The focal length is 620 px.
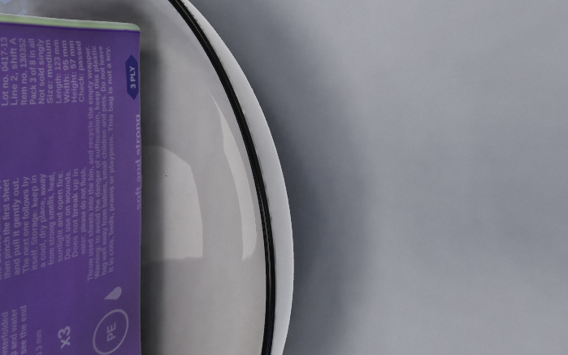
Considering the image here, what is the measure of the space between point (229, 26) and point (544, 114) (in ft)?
0.312

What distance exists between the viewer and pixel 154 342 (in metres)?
0.207

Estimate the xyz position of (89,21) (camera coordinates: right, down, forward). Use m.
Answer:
(-0.053, -0.043, 0.171)

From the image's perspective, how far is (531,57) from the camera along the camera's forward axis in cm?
13.6

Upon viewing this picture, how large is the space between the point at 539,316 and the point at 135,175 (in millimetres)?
116

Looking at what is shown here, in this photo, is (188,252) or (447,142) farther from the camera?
(188,252)

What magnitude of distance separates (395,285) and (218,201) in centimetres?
5.6

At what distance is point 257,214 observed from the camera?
0.174 meters

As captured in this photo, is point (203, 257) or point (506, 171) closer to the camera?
point (506, 171)

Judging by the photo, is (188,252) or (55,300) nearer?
(55,300)

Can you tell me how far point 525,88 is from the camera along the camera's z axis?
5.40 inches

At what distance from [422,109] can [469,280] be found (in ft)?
0.141

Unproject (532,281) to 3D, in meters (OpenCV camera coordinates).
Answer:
(0.056, 0.024, 0.141)

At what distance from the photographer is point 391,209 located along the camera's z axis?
6.32 inches

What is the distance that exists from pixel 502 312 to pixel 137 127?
11.3 cm

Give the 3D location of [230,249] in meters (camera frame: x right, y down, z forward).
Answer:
(-0.016, 0.021, 0.183)

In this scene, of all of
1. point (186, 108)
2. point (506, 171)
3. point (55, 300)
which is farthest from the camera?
point (186, 108)

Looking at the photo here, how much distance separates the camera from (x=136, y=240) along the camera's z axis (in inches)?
7.48

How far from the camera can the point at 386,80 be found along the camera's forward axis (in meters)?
0.157

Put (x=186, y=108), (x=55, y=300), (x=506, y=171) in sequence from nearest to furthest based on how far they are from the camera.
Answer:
(x=506, y=171) → (x=55, y=300) → (x=186, y=108)

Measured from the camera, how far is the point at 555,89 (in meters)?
0.133

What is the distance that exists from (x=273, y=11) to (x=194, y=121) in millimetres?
40

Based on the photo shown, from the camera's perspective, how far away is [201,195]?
7.37 inches
